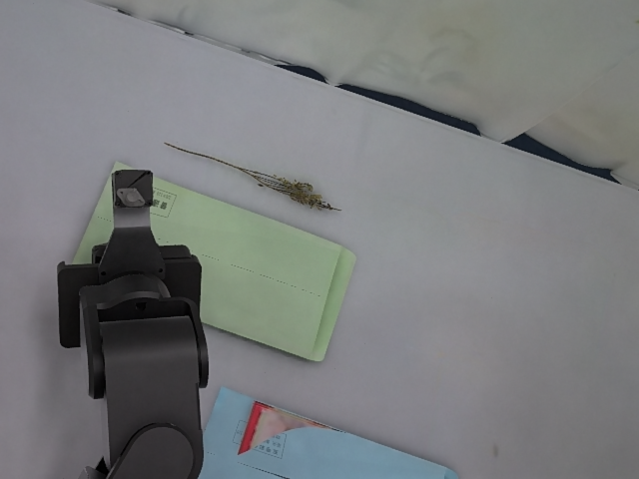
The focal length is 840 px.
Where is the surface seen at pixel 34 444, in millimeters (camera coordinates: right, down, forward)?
(-224, 161, 663)

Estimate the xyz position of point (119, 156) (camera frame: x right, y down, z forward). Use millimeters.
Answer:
(-177, -74, 747)

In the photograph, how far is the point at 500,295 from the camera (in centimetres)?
83.1

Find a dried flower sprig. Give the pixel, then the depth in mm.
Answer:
(302, 194), 782 mm

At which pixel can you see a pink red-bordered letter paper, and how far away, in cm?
(264, 423), 71.8 cm

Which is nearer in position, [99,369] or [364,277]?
[99,369]

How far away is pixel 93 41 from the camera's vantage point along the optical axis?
768 mm

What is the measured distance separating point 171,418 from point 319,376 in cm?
24.5

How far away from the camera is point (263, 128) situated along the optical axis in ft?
2.619

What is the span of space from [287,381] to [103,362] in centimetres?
24.5

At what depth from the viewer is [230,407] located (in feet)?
2.350

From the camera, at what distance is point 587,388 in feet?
2.734

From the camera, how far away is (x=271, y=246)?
757mm

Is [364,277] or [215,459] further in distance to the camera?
[364,277]

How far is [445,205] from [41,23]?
1.363 feet

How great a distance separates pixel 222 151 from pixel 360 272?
171mm

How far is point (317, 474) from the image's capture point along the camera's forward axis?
71.0 centimetres

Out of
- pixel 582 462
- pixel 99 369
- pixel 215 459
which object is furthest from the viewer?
pixel 582 462

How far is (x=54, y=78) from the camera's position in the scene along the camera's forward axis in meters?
0.747
